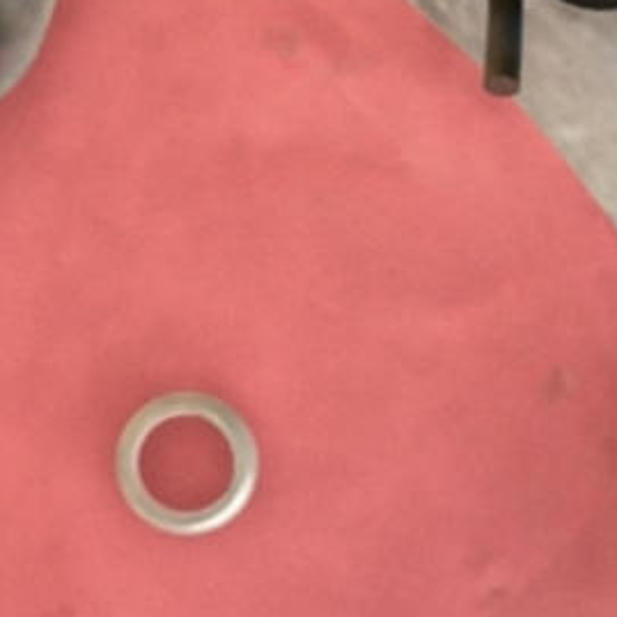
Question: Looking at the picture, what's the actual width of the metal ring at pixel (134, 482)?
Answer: 3.7 centimeters

